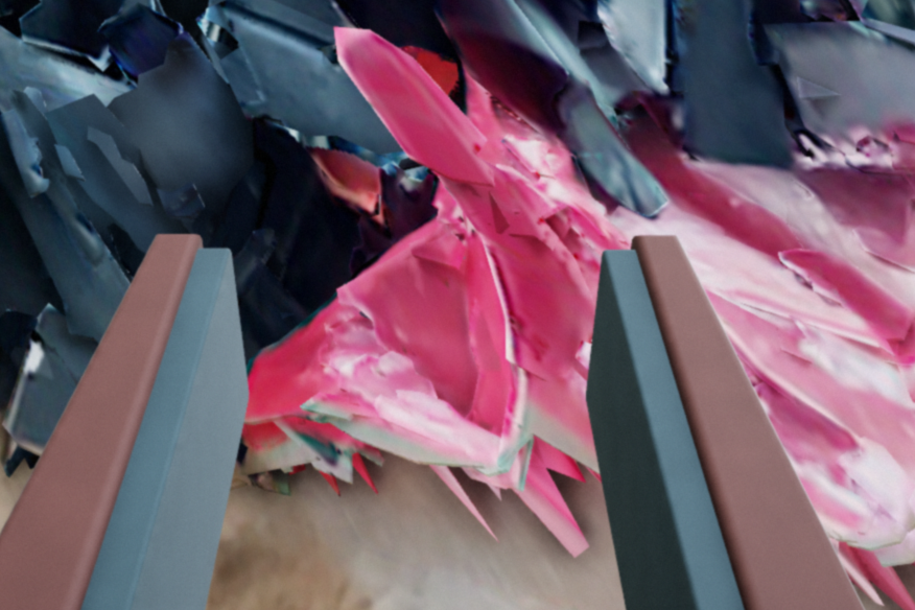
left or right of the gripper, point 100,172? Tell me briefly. Left, judging by the image.
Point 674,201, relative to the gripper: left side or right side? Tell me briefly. Right.
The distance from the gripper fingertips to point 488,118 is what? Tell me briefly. 0.210 m in a straight line.
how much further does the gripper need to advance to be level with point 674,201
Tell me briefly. Point 674,201: 0.179 m.
